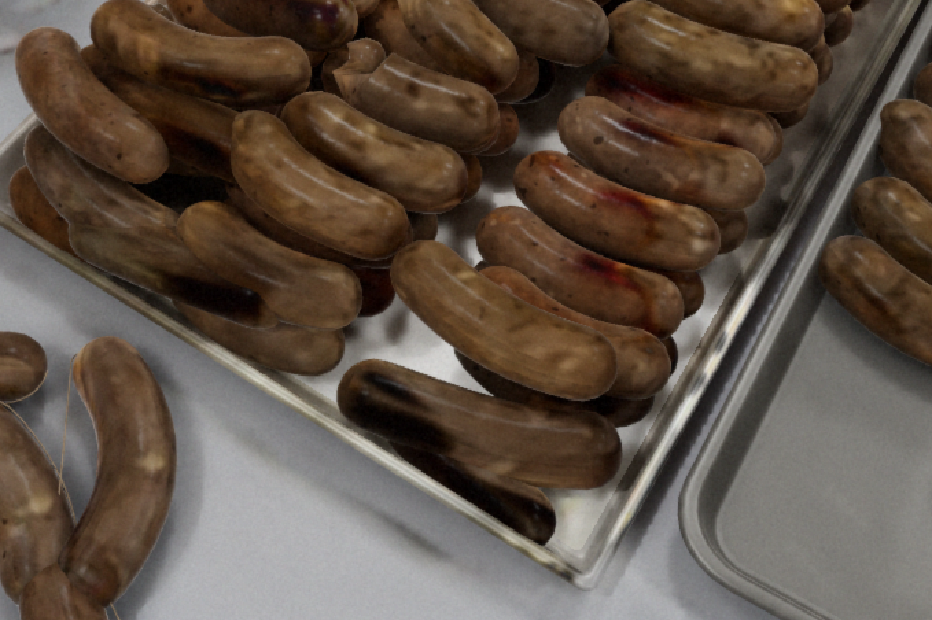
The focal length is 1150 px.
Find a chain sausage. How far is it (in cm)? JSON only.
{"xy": [129, 387], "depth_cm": 50.7}
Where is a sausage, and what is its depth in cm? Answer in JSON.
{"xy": [260, 84], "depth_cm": 52.2}
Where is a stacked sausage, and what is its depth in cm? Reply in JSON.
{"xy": [721, 81], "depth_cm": 54.4}
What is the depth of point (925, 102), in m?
0.597
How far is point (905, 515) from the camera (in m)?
0.501
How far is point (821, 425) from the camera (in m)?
0.524
